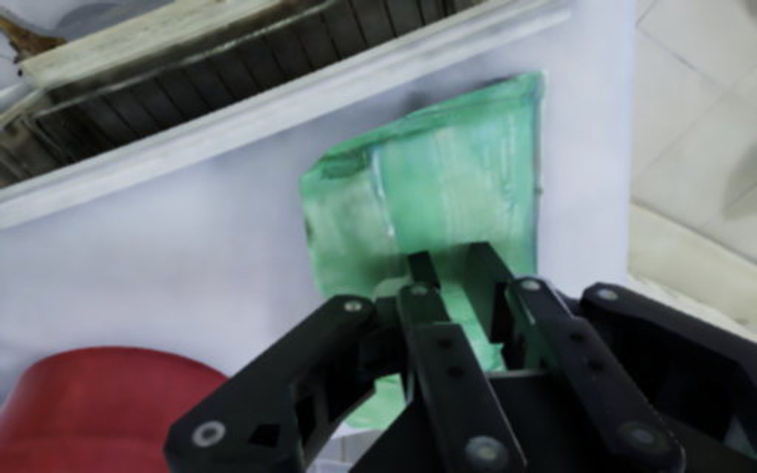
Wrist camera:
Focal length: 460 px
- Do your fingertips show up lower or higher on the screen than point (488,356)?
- higher
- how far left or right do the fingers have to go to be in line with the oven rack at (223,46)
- left by 103 mm
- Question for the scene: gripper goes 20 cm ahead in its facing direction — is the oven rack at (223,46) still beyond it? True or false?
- false
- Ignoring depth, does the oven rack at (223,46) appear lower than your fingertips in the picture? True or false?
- false
